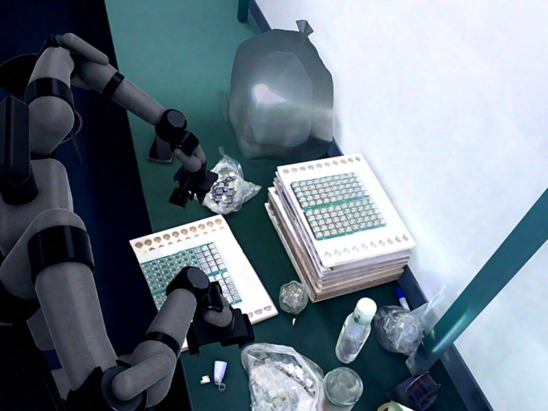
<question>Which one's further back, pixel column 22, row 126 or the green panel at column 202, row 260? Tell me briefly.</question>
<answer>The green panel at column 202, row 260 sits farther back.</answer>
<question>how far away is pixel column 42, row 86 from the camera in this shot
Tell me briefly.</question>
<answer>The depth is 0.99m.</answer>
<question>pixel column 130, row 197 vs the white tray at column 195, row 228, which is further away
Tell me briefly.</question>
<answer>I think pixel column 130, row 197.</answer>
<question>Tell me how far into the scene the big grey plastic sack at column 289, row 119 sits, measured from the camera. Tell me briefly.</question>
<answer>Depth: 1.73m.</answer>
